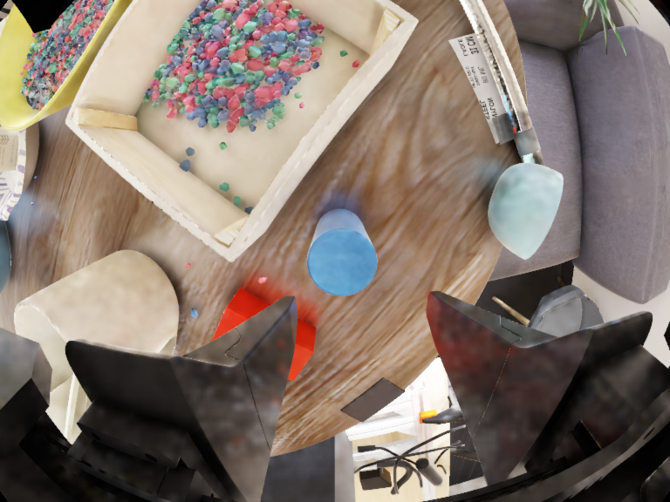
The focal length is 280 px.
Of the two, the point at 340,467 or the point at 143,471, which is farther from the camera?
the point at 340,467

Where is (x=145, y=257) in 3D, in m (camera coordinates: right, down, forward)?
(-0.133, 0.005, 0.168)

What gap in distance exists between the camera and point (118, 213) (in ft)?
0.559

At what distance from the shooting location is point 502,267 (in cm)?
88.8

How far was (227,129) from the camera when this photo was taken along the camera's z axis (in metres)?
0.148

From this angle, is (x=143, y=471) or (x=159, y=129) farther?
(x=159, y=129)

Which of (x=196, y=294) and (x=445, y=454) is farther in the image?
(x=445, y=454)

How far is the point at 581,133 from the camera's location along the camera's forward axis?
2.336 ft

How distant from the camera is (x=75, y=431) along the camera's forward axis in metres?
0.089

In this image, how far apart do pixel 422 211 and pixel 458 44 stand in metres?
0.117

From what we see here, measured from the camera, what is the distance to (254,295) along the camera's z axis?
0.186m

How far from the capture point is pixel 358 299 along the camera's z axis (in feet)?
0.617

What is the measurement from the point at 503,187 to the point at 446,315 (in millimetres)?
92

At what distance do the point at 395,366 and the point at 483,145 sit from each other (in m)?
0.173

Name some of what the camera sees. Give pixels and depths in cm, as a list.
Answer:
- light brown box (206, 99): 14.1 cm
- ladle (482, 76): 14.4 cm
- blue block (335, 254): 11.6 cm
- teal spoon (525, 190): 12.2 cm

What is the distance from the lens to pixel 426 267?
0.182 metres

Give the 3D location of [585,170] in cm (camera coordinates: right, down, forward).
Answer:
(94.1, -30.3, 74.2)

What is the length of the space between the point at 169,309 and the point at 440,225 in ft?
0.620
